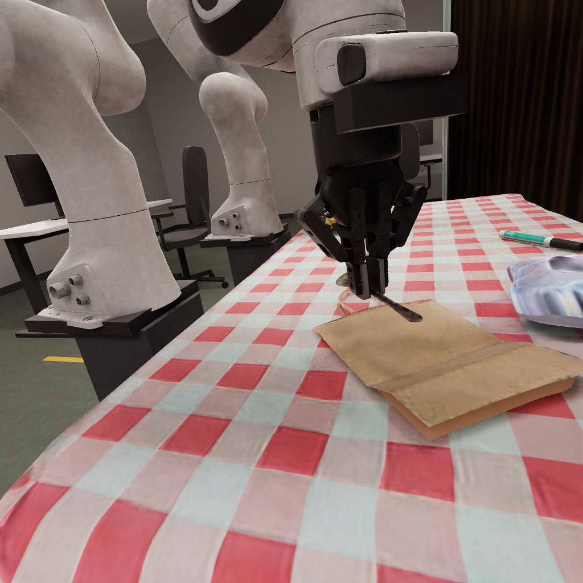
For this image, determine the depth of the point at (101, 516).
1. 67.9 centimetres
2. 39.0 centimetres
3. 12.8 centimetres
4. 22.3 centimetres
4
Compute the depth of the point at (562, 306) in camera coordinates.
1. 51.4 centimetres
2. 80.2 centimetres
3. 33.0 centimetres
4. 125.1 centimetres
3
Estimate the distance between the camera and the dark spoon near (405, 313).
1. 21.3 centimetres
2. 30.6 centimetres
2
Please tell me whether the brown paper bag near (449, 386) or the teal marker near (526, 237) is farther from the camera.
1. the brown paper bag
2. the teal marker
2
